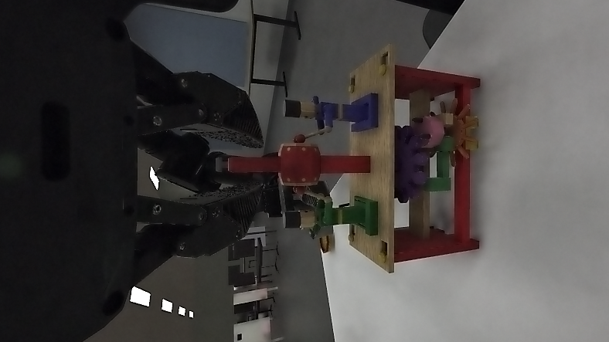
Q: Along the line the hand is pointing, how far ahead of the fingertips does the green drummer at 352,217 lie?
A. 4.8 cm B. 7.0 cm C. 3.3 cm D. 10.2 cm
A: A
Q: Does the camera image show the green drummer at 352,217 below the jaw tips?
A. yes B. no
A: A
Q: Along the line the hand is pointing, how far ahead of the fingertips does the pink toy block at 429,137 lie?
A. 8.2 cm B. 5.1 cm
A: B
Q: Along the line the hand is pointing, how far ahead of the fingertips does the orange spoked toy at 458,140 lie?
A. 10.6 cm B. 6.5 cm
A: B
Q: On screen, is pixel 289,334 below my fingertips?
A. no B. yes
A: B
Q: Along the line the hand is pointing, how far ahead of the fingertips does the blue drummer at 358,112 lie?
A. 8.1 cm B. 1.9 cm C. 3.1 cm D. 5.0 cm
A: D
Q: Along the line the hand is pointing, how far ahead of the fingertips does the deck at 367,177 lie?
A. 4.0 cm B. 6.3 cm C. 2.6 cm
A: B
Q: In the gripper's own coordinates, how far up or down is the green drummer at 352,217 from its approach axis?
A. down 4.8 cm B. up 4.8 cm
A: A
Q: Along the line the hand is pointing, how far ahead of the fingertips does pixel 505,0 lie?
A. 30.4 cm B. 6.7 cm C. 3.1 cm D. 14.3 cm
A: B
